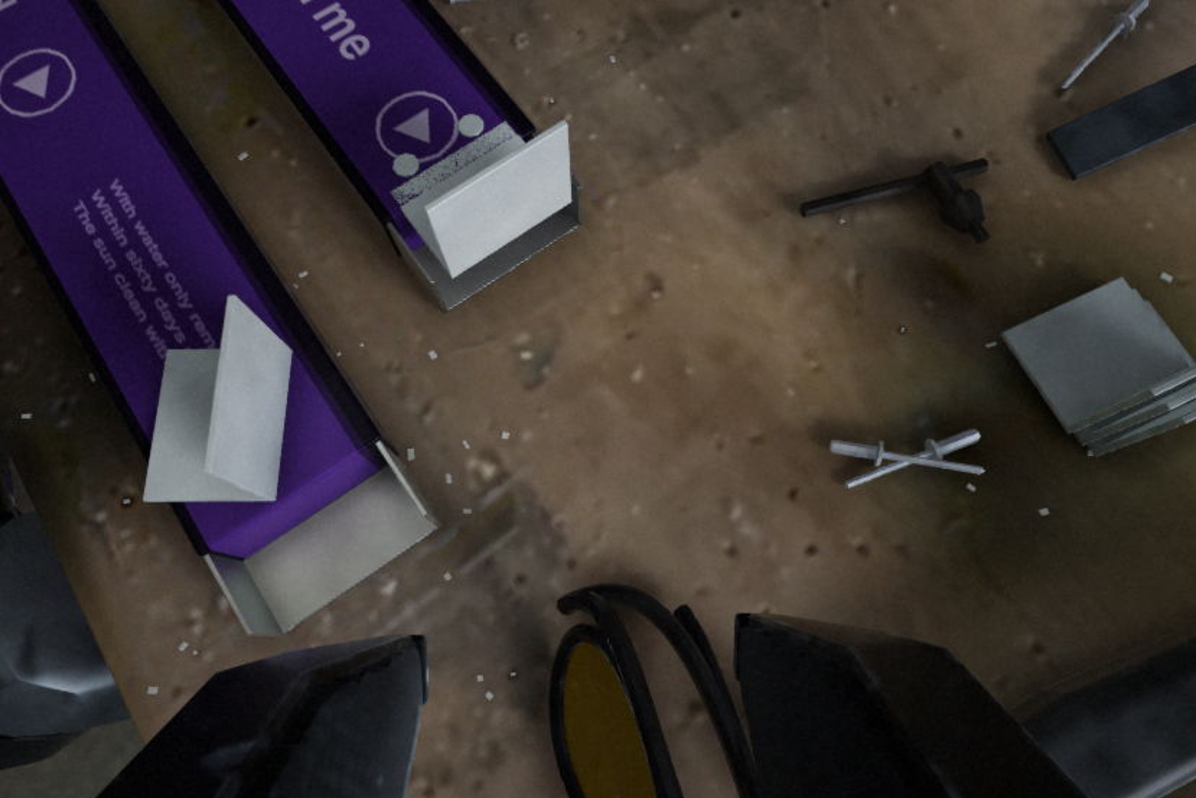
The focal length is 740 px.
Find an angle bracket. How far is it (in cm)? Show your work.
Location: (199, 414)
Edge pixels: (160, 394), (285, 408)
Apparent size = sqrt((285 - 160)^2 + (408 - 394)^2) = 126 px
Real size: about 3.5 cm
Depth = focal length * real size / apparent size = 740 * 3.5 / 126 = 20.6 cm
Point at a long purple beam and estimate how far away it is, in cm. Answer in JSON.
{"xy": [452, 173], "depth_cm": 21.8}
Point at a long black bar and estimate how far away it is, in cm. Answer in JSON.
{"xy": [1071, 142], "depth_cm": 23.7}
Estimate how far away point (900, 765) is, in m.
0.036
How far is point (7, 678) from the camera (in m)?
0.272
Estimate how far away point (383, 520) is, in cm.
21.0
